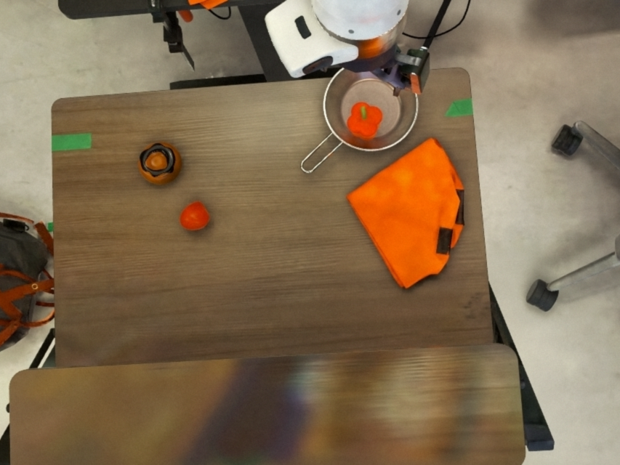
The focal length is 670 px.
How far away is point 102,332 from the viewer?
97.4 cm

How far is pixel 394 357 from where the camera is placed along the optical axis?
2.677 feet

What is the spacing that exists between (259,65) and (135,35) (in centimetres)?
34.2

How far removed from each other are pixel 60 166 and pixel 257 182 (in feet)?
0.977

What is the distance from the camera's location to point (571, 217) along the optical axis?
1.623 m

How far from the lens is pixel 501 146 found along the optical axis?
1.653 meters

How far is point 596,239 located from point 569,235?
0.065 metres

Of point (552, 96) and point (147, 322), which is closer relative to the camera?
point (147, 322)

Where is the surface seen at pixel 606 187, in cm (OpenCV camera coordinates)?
(72.4, -10.9, 162.6)

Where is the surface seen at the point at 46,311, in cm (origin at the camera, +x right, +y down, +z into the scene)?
(-66.8, 20.0, 170.4)

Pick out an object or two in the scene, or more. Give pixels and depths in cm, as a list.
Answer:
- orange bell pepper (366,120): 92.5 cm
- orange brown round toy (153,165): 97.5 cm
- red fruit (198,220): 94.7 cm
- clamp (174,42): 108.1 cm
- orange folded cloth (405,202): 95.0 cm

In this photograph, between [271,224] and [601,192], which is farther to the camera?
[601,192]

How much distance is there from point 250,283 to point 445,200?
0.302m

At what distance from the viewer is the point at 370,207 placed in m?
0.956

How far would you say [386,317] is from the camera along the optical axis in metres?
0.952

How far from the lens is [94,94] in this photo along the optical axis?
1.763 m

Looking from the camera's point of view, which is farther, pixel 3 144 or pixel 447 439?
pixel 3 144

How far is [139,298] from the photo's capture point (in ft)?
3.205
